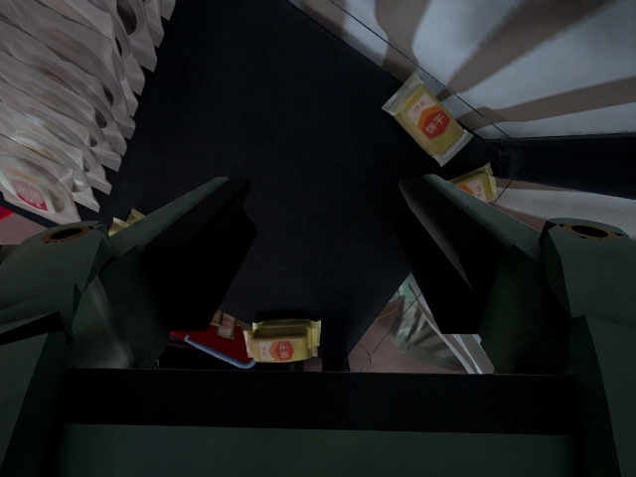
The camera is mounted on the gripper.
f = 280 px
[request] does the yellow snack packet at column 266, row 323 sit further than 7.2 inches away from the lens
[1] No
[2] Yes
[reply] 2
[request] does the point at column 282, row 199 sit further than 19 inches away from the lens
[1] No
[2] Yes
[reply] 1
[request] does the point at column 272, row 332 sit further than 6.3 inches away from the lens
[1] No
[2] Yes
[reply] 2
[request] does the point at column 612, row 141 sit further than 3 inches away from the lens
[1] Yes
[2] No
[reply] 1
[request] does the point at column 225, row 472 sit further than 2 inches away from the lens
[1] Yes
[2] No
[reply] 2
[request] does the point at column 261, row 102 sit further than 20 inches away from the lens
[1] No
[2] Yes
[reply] 1
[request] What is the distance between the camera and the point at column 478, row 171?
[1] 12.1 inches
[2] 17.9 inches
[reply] 1
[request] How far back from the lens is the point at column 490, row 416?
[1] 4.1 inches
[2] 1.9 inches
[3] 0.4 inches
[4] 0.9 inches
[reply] 4
